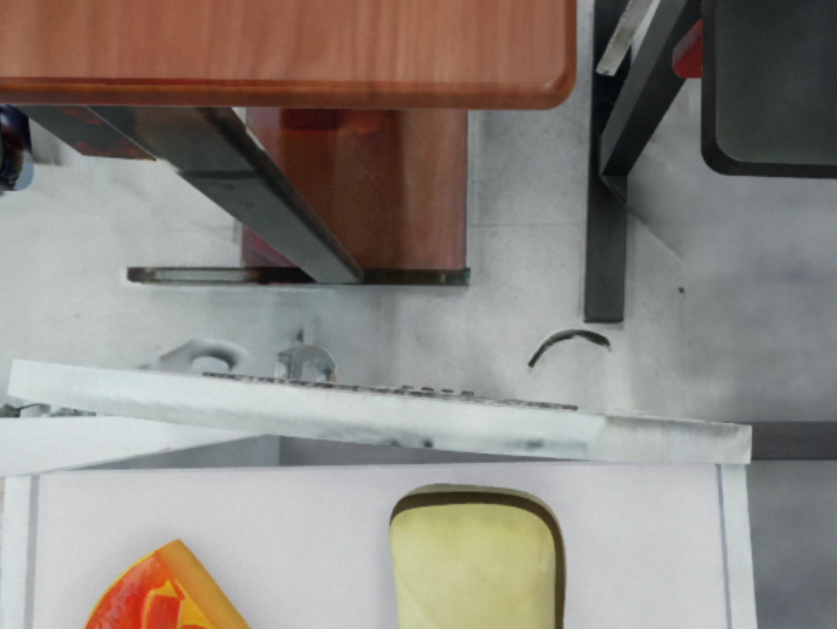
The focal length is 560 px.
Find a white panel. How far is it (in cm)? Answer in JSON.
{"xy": [675, 444], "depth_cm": 16.6}
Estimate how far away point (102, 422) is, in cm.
56.9
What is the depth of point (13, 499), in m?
0.191
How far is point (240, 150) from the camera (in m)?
0.443
